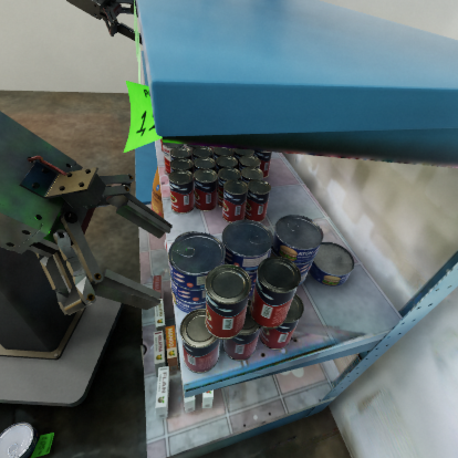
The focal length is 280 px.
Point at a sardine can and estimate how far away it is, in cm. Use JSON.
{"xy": [177, 193], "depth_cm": 63.2}
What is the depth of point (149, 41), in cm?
16.9
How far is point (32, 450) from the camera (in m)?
0.76
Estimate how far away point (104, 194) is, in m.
0.28
